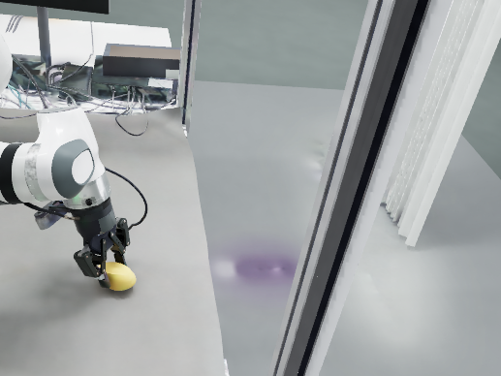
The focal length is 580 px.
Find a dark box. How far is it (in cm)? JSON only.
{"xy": [120, 56], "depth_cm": 174.9}
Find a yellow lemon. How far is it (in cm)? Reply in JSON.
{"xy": [121, 276], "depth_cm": 113.6}
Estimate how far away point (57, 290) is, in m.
1.14
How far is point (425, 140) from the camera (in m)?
2.46
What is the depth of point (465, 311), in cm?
237.7
